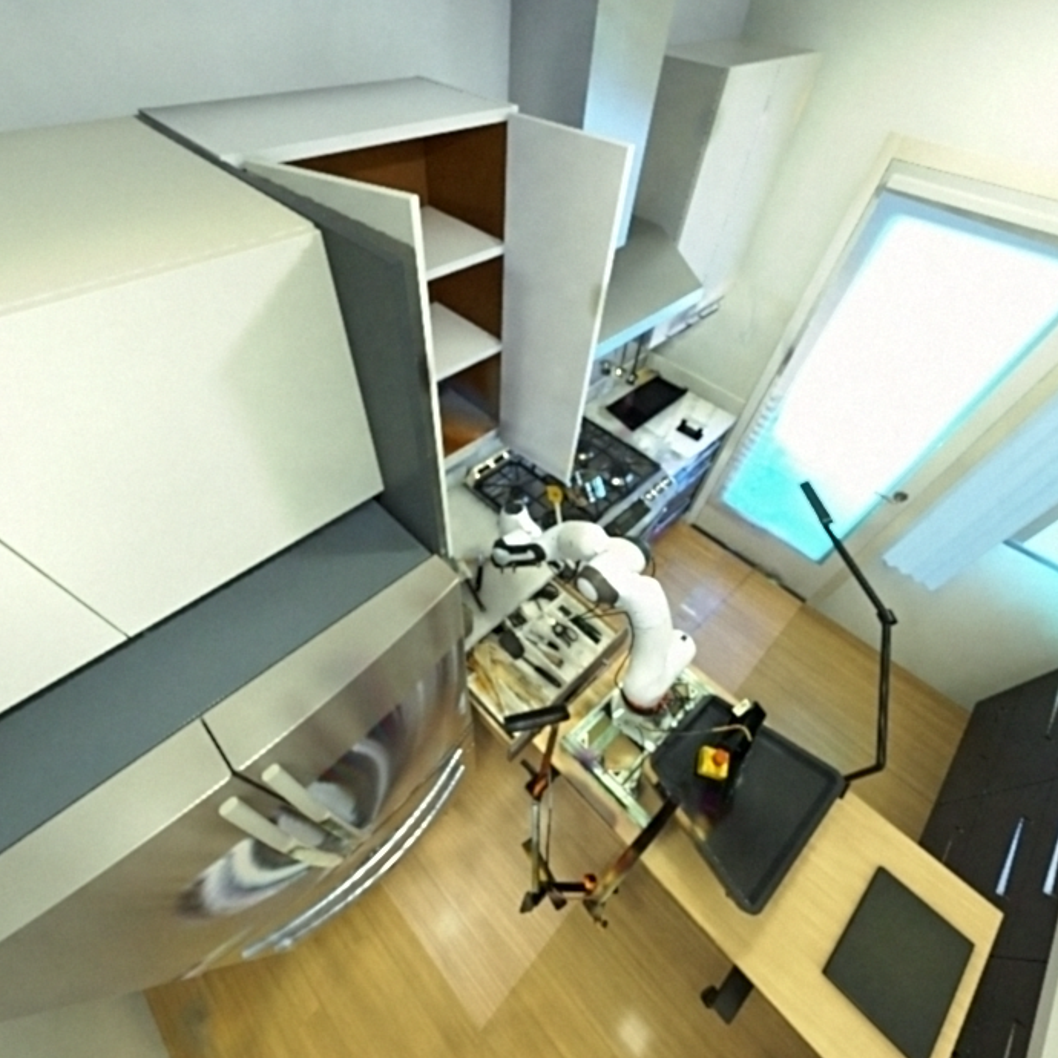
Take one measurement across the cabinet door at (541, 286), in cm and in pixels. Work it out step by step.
Real size: about 83.6 cm
Endpoints: (511, 449), (571, 127)
Size in pixels = sqrt((571 - 511)^2 + (449 - 127)^2) = 328 px
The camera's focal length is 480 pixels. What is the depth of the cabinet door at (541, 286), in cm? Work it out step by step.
Depth = focal length * real size / size in pixels = 480 * 83.6 / 328 = 122.3 cm
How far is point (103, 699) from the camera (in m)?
0.738
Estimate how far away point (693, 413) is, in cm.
262.3
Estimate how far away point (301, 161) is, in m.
1.041
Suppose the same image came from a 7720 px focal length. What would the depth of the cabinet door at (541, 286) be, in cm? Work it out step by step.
Depth = focal length * real size / size in pixels = 7720 * 83.6 / 328 = 1967.7 cm
